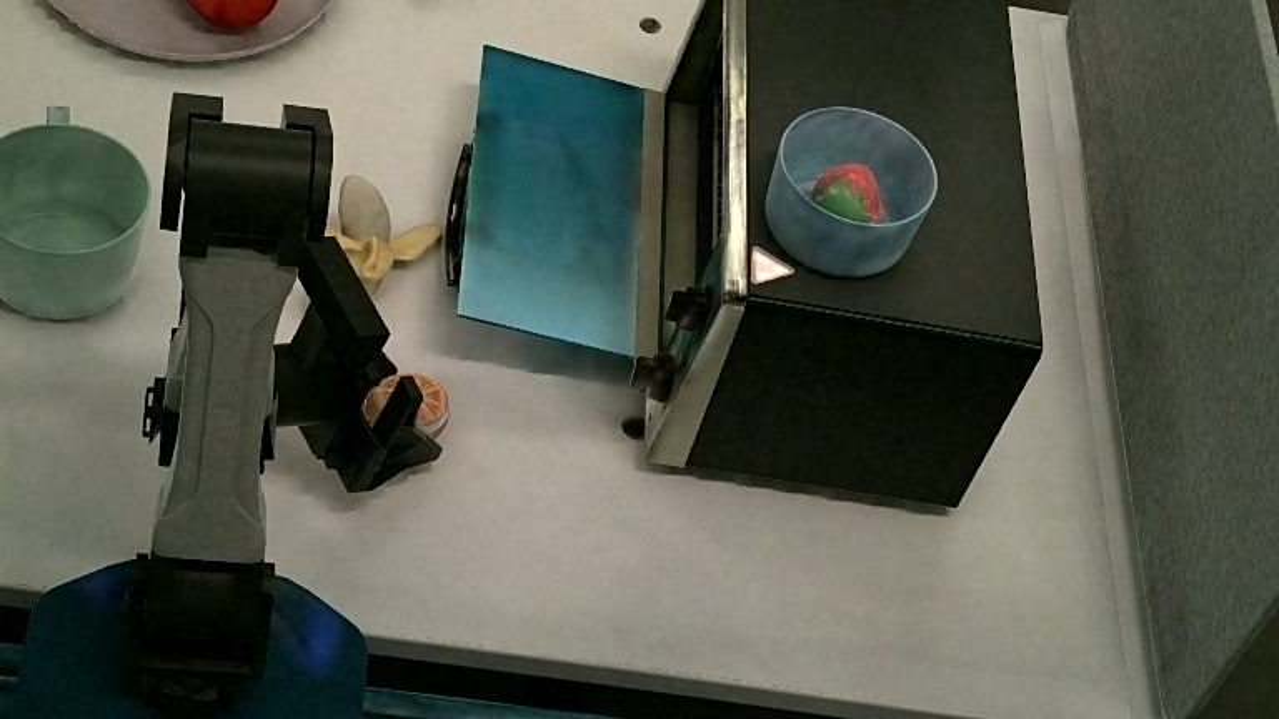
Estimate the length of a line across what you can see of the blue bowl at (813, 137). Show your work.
Actual span ≈ 12.2 cm
Edges: (809, 266), (883, 116)
Apparent span = √((883 - 809)² + (266 - 116)²) = 167 px
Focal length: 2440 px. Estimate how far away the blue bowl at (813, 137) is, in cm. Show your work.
Distance = focal length × actual span / apparent span = 2440 × 12.2 / 167 = 178.3 cm
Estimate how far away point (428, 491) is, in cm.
175.1
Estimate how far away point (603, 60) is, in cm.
207.3
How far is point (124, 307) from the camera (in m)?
1.798
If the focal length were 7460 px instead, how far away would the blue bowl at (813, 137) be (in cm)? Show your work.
Distance = focal length × actual span / apparent span = 7460 × 12.2 / 167 = 545.0 cm
